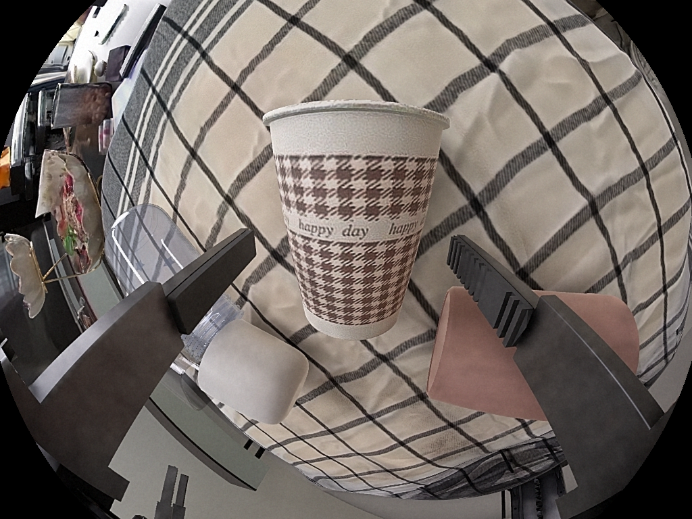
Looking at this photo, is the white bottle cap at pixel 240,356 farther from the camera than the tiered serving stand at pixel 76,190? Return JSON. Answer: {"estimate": false}
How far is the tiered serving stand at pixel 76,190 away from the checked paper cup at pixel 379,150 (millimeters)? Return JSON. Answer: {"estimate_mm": 520}
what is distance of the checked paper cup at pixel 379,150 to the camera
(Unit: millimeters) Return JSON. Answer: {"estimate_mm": 65}
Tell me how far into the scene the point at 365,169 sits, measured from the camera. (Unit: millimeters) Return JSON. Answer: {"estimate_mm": 68}
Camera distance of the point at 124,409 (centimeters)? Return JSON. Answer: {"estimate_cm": 2.9}
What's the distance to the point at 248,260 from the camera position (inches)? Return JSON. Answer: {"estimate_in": 3.7}
